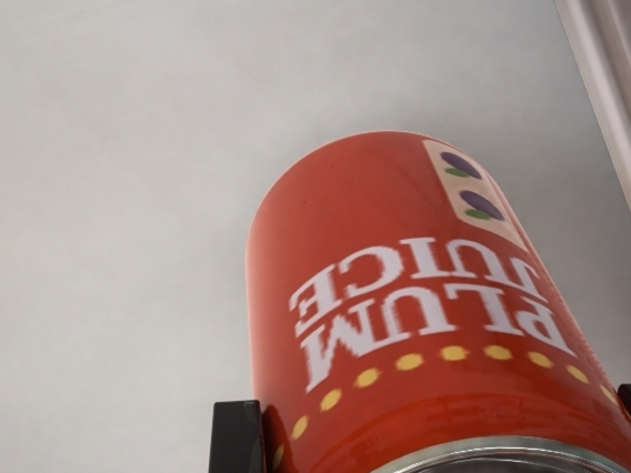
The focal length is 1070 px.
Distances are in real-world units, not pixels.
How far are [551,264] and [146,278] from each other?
0.361 ft

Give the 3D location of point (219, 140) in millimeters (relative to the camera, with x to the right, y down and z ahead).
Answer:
(-24, -24, 272)

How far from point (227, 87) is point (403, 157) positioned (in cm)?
7.8

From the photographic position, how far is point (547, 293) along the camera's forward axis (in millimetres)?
169

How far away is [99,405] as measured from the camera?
30.6cm

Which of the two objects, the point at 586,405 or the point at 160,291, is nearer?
the point at 586,405

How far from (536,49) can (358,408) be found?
0.152m

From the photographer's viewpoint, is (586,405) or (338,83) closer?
(586,405)

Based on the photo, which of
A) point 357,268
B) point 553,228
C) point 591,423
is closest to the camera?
point 591,423

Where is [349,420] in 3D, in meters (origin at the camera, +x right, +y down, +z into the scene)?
(0.004, 0.024, 0.139)

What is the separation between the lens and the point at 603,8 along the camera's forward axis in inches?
10.22

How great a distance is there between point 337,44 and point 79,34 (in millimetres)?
62

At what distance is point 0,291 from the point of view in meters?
0.288

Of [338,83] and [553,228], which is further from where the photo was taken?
[553,228]

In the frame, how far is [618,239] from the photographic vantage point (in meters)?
0.291

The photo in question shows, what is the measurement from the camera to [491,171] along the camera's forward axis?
28.0 centimetres

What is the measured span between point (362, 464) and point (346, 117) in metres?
0.149

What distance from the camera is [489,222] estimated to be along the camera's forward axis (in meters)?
0.184

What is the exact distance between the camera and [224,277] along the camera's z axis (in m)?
0.290

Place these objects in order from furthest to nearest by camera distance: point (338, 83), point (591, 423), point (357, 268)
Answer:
point (338, 83)
point (357, 268)
point (591, 423)

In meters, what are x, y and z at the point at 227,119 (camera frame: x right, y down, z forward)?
(-0.022, -0.029, 0.270)

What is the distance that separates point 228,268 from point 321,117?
4.9cm

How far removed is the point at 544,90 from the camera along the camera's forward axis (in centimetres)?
27.1
